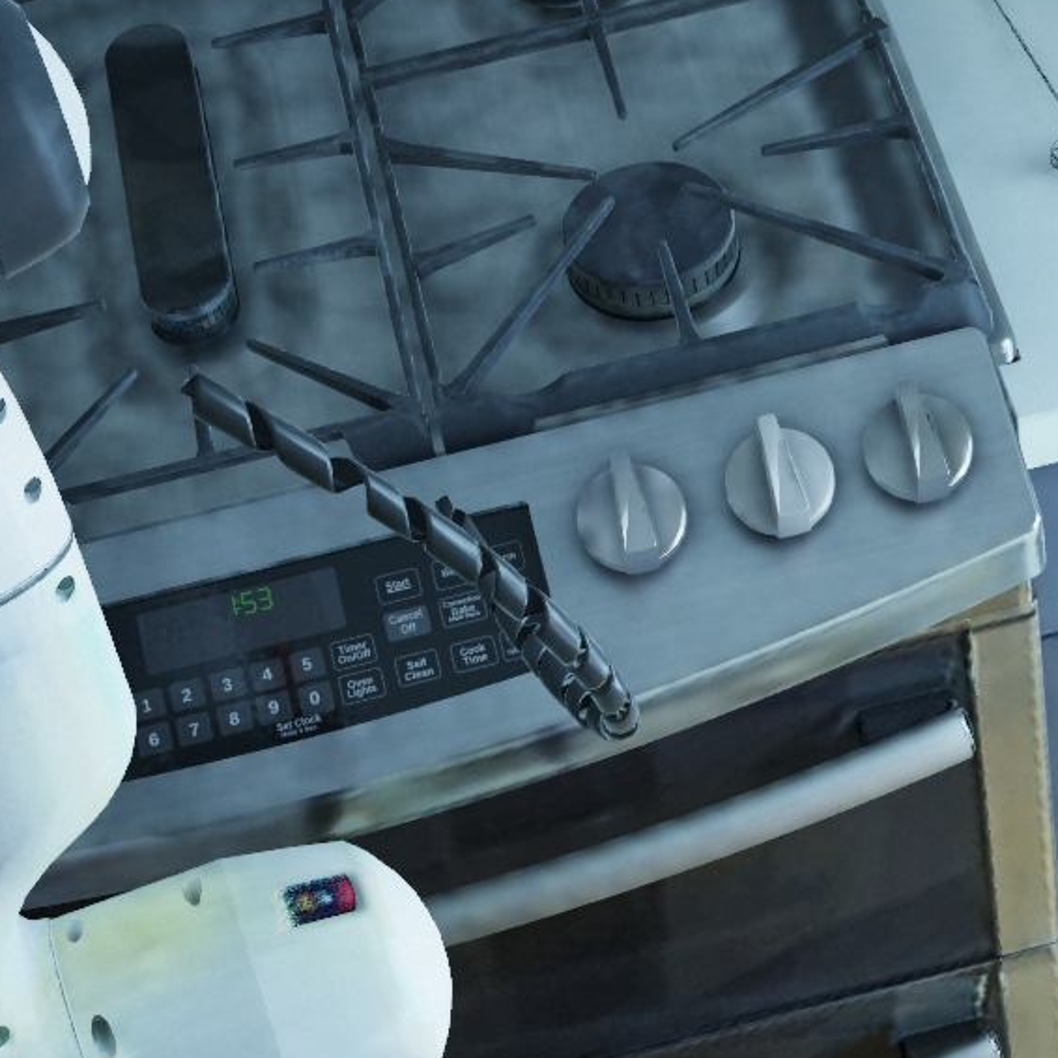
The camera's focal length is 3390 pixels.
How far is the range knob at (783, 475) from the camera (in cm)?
163.2
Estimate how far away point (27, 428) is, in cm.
113.3
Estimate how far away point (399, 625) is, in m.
1.594
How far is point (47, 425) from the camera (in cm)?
175.6
